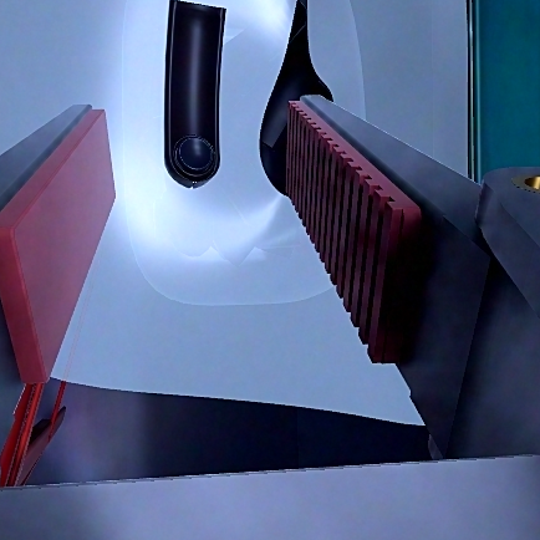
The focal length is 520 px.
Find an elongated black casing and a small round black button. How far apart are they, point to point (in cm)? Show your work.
Elongated black casing: pixel (200, 107), depth ≈ 24.1 cm
Small round black button: pixel (187, 157), depth ≈ 23.1 cm
Difference across the image ≈ 2.6 cm
Depth difference = 24.1 - 23.1 = 1.0 cm
Straight-line distance = √(difference across the image² + depth difference²) = √(2.6² + 1.0²) = 2.8 cm
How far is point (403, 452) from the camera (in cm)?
103.6
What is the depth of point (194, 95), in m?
0.240
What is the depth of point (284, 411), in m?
0.978
